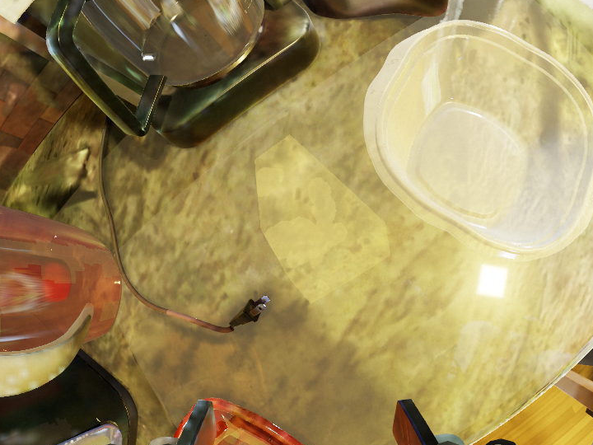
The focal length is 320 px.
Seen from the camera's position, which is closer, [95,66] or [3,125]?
[95,66]

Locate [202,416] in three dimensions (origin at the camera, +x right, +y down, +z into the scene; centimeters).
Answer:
(-4.0, 8.2, 11.6)

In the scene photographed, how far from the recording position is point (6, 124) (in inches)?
13.21

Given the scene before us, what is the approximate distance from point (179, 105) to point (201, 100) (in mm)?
26

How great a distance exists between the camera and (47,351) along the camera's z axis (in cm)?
16.2

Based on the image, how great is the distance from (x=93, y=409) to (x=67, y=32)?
334mm

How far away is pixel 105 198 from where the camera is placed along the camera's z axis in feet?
1.132

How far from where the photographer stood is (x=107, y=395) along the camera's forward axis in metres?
0.276

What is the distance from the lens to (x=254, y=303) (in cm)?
27.8

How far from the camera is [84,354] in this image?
322 mm

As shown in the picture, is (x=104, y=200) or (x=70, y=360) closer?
(x=70, y=360)

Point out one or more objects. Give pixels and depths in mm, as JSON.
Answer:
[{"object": "clear plastic container", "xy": [525, 161], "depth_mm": 239}]

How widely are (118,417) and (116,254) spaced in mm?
184

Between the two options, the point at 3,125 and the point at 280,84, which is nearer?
the point at 280,84

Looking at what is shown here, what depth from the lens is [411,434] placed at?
4.28 inches

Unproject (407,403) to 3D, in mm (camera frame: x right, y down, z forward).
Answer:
(51, 83, 126)

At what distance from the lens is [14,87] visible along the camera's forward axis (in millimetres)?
304

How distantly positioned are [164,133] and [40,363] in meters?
0.230
